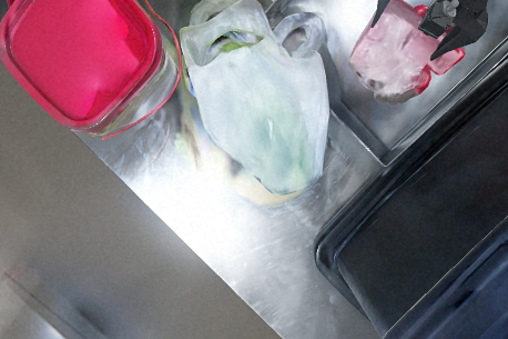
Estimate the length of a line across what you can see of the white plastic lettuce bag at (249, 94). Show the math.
Actual span ~ 20.6 cm
Edges: (196, 97), (328, 91)
Span in pixels = sqrt((328 - 196)**2 + (97 - 91)**2) = 132 px
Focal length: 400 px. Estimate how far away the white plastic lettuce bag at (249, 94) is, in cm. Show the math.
Distance = focal length * actual span / span in pixels = 400 * 20.6 / 132 = 62.4 cm
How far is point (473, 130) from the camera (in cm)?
56.6
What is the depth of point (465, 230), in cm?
42.5
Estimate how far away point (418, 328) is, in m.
0.371
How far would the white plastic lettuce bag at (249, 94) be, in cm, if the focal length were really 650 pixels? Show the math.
Distance = focal length * actual span / span in pixels = 650 * 20.6 / 132 = 101.4 cm
